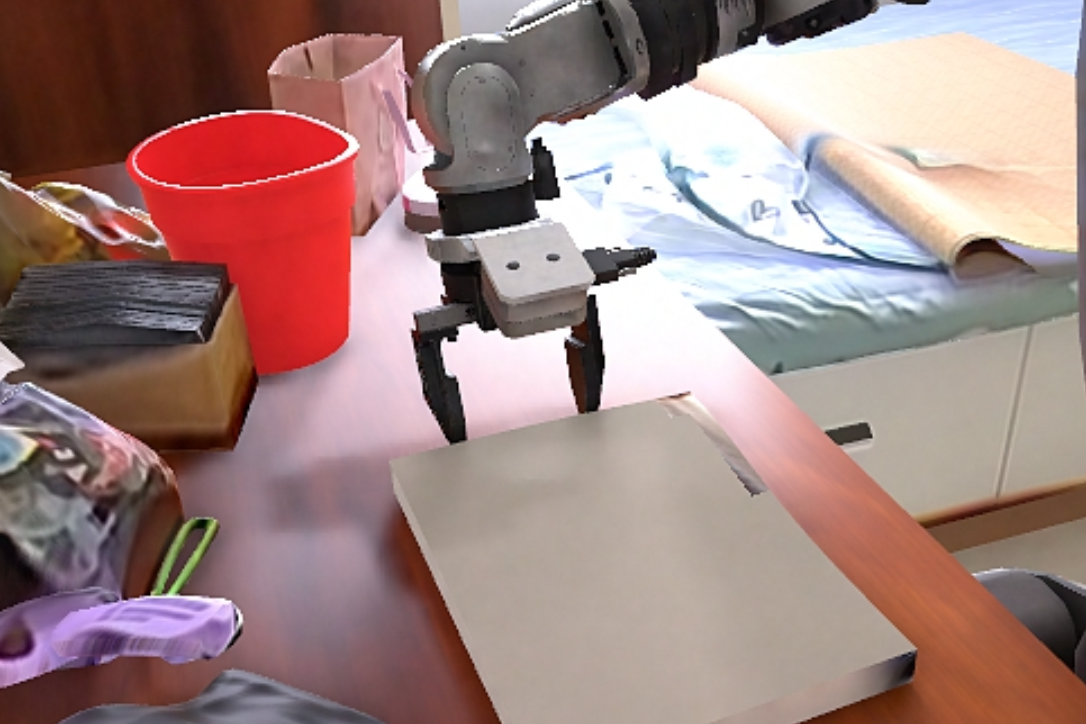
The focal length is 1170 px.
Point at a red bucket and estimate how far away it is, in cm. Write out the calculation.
Position in the image: (295, 293)
Edge pixels: (164, 241), (350, 241)
Apparent size = 350 - 164 = 186 px
Physical size: about 11.2 cm
Depth = focal length * physical size / apparent size = 1170 * 11.2 / 186 = 70.5 cm
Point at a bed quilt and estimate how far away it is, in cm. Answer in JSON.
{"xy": [695, 154], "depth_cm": 177.0}
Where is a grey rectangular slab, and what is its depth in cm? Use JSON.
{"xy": [599, 675], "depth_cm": 46.8}
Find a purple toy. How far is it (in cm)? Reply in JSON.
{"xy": [183, 626], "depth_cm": 43.8}
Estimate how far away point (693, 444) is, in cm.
60.6
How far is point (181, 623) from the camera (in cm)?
43.9
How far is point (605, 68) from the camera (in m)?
0.575
